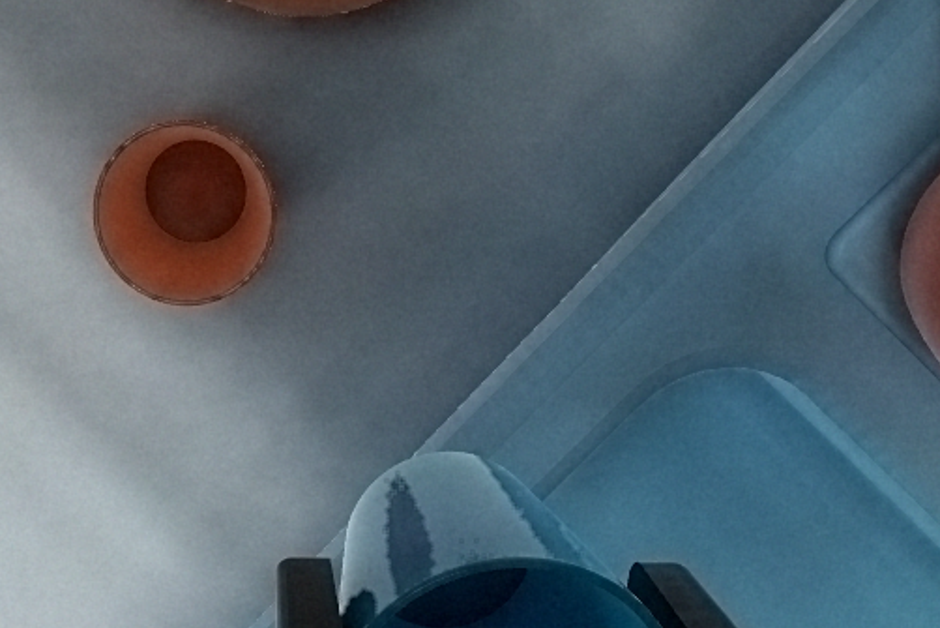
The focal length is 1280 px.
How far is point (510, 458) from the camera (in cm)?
25.7
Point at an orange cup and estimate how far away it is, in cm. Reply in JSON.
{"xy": [188, 175], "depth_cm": 33.4}
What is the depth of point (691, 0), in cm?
32.3
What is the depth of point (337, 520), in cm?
36.7
